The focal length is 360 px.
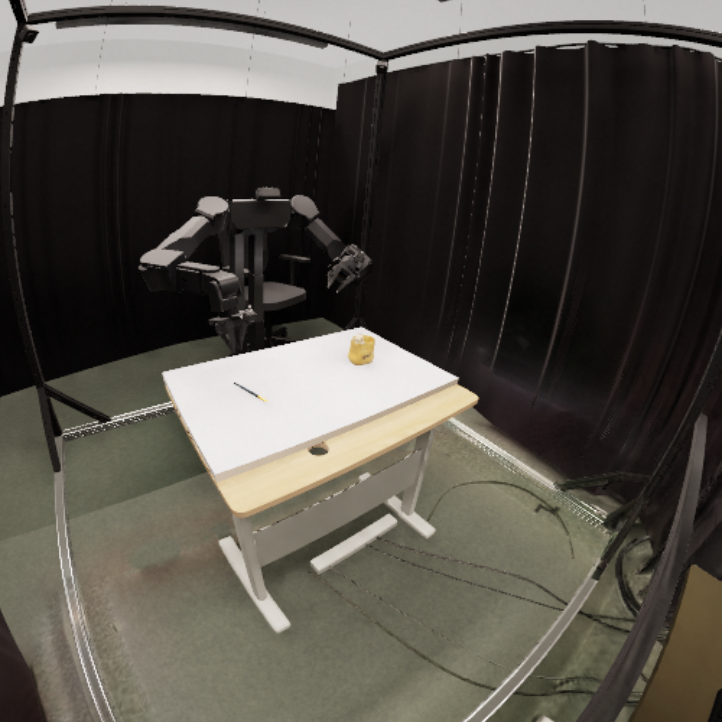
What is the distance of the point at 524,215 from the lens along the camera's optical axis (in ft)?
5.472

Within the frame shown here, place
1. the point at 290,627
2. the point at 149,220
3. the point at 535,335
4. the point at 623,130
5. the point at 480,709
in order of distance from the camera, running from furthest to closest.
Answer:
the point at 149,220, the point at 535,335, the point at 623,130, the point at 290,627, the point at 480,709

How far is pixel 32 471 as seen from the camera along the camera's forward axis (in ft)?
4.147

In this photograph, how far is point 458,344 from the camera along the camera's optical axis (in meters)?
2.332

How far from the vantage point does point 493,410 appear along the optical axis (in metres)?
2.099

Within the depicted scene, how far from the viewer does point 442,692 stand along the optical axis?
76.1 centimetres

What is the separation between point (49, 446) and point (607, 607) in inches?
100.92

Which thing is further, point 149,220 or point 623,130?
point 149,220

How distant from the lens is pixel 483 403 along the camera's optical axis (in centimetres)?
217.4

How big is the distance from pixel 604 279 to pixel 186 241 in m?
1.748

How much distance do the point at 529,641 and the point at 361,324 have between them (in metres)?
2.108

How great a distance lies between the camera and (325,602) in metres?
1.051

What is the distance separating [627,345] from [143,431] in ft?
8.199

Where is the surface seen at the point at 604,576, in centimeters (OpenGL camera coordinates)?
(103.1, -91.4, -110.6)

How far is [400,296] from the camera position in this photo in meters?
2.672

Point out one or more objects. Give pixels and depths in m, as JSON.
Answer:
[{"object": "mustard yellow holder", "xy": [361, 351], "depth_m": 1.145}]

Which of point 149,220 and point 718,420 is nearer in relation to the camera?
point 718,420

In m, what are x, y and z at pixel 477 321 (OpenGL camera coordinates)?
(0.713, 0.244, -2.146)
